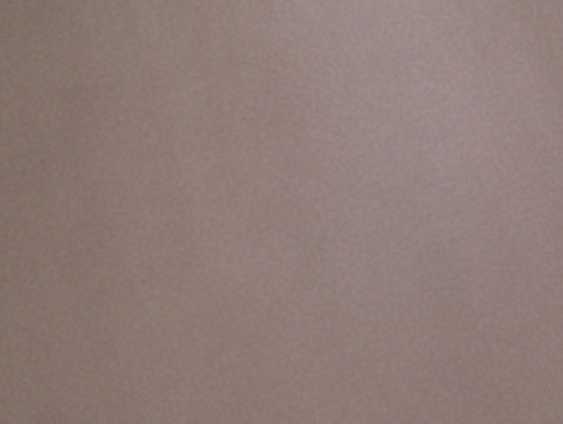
depth reading for the point at column 102, row 79	339mm
line length the point at column 417, row 303 to the point at column 438, row 52	71mm
the point at column 388, row 279 distance to camera	303mm
distance camera to the point at column 438, row 52	333mm
spatial distance the point at column 388, row 279 to the point at column 449, row 208	24mm
the point at column 249, row 297 z distance from camera	305mm
